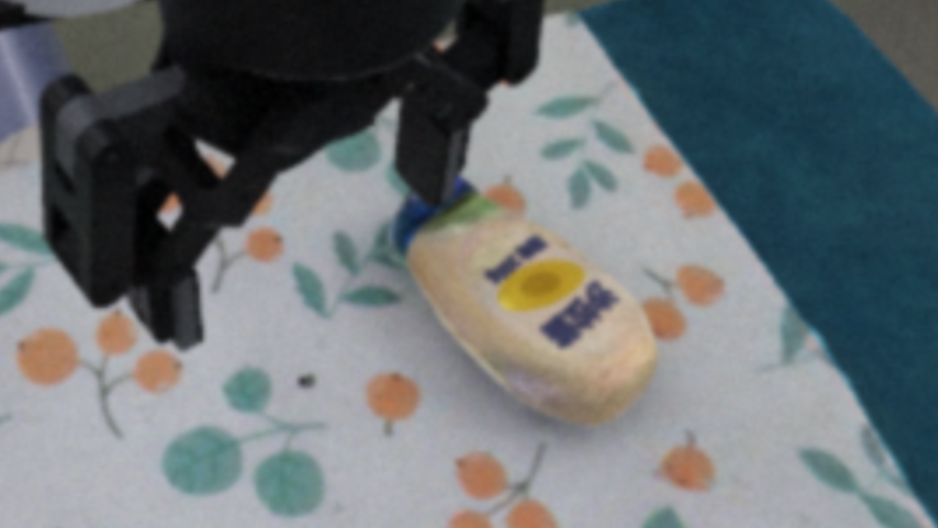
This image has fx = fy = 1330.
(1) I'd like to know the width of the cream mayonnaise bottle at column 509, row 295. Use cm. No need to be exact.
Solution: Roughly 7 cm
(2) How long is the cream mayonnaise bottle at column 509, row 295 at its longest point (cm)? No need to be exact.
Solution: Roughly 12 cm
